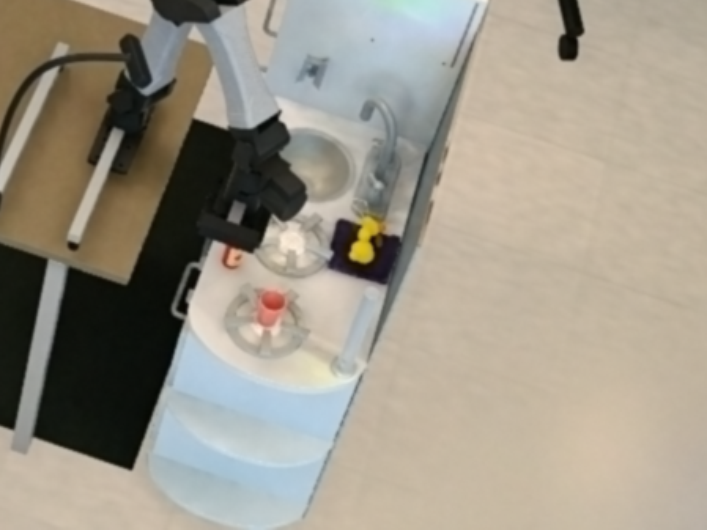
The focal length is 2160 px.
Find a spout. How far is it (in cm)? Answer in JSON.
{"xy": [389, 120], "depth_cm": 357.9}
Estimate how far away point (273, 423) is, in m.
3.631
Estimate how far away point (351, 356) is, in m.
3.396
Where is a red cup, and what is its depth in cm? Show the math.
Pixel: (274, 298)
Endpoints: (260, 325), (277, 291)
Size in pixels = sqrt((277 - 260)**2 + (325 - 291)**2) = 38 px
Real size ~ 6.1 cm
Distance = focal length * real size / size in pixels = 2160 * 6.1 / 38 = 346.7 cm
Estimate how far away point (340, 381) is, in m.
3.425
